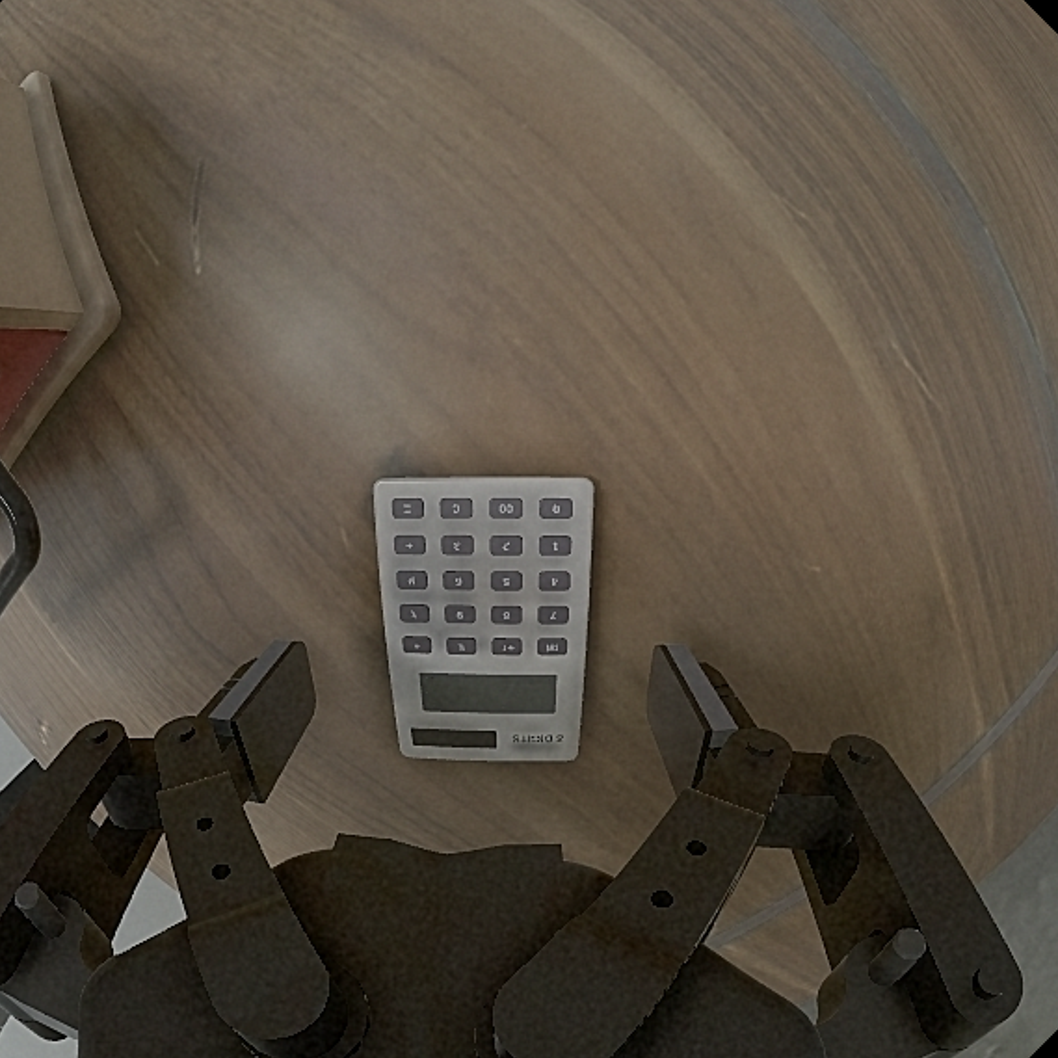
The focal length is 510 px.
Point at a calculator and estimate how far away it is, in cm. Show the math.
Location: (512, 610)
Edge pixels: (383, 619), (587, 619)
Size in pixels = 587 - 383 = 204 px
True size: about 5.4 cm
Distance from the camera = focal length * true size / size in pixels = 510 * 5.4 / 204 = 13.5 cm
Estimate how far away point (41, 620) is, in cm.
14.4
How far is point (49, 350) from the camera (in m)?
0.104
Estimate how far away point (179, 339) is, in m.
0.118
